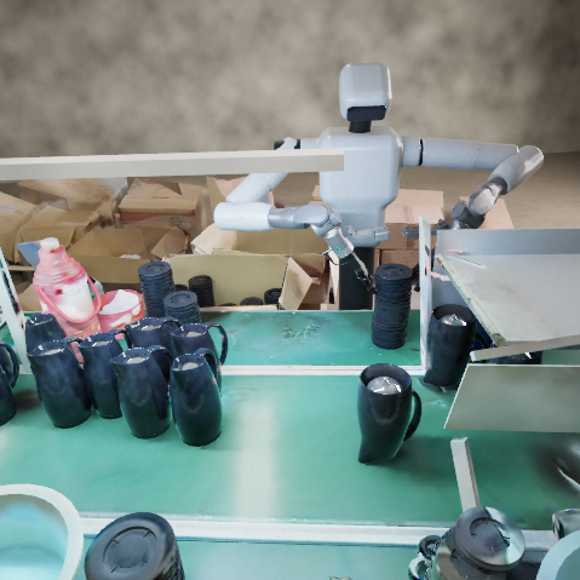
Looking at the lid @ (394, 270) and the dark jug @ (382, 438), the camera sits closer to the dark jug.
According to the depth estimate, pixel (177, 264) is 245 centimeters from the camera.
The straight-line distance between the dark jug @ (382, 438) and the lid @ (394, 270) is 58 centimeters.
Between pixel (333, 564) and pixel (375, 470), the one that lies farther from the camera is pixel (375, 470).
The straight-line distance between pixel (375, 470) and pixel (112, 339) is 76 centimeters.
